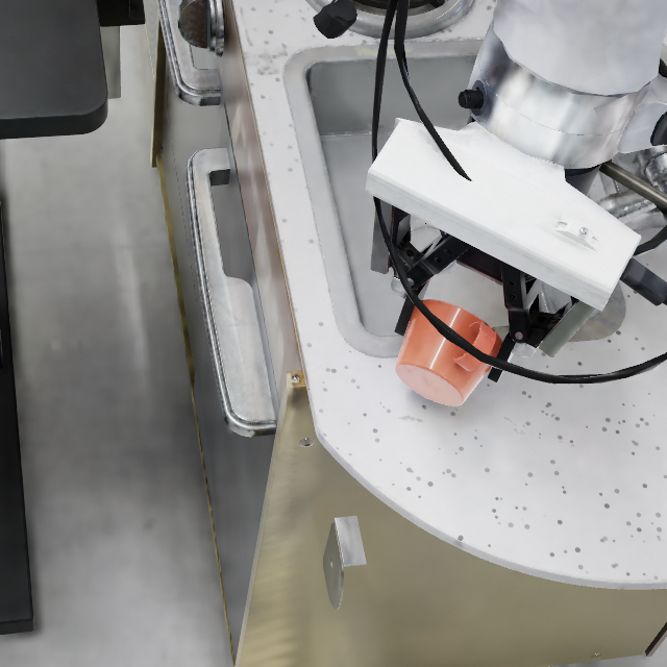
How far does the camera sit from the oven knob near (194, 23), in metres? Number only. 1.19
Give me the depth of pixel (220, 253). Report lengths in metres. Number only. 1.17
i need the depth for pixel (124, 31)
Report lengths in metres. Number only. 1.86
